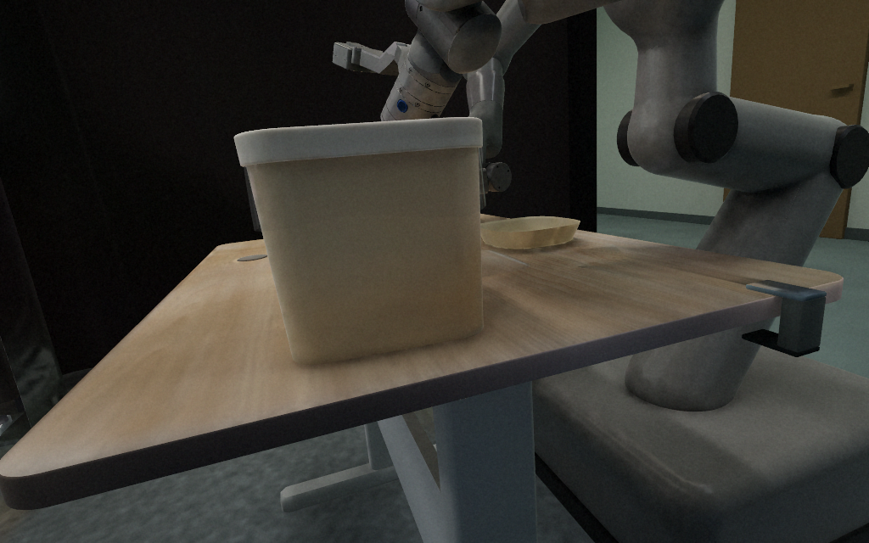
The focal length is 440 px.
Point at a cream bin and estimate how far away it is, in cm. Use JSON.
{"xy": [389, 300], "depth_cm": 28.8}
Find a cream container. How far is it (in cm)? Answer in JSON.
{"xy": [442, 176], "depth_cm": 27.4}
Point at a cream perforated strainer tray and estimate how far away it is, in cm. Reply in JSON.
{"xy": [533, 228], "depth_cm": 70.2}
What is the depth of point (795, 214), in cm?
76.7
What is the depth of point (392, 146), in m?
0.262
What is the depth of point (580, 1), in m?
0.369
